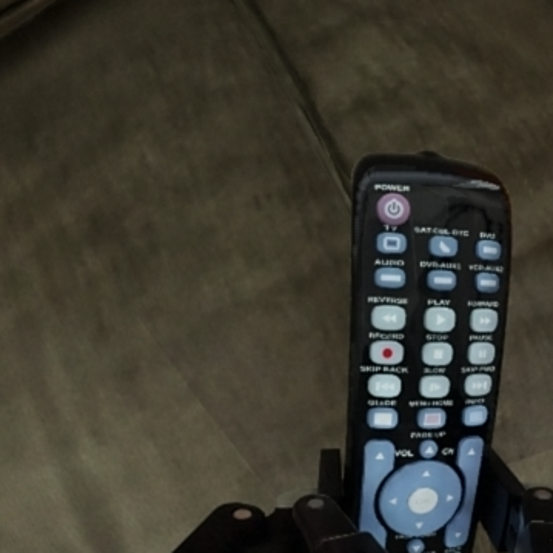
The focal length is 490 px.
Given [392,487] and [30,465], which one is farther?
[30,465]

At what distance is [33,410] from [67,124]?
20.8 centimetres

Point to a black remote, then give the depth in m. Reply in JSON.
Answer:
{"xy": [447, 342], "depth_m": 0.127}

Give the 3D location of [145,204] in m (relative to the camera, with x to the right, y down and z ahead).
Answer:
(-0.086, -0.049, 0.312)

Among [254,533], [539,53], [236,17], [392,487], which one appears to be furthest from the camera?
[236,17]

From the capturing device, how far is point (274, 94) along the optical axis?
319 mm

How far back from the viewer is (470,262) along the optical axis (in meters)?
0.127

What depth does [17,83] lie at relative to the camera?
0.315 meters

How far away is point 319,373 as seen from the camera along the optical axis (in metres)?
0.303

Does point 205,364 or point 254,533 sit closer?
point 254,533

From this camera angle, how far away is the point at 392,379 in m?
0.126

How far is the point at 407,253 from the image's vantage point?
0.126 meters

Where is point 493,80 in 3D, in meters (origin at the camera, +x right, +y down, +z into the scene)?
(0.139, -0.135, 0.285)

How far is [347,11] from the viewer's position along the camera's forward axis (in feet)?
0.968

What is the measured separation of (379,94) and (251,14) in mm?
116

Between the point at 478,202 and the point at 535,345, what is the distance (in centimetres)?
21.4

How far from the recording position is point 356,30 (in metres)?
0.295

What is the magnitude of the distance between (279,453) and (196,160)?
0.650 feet
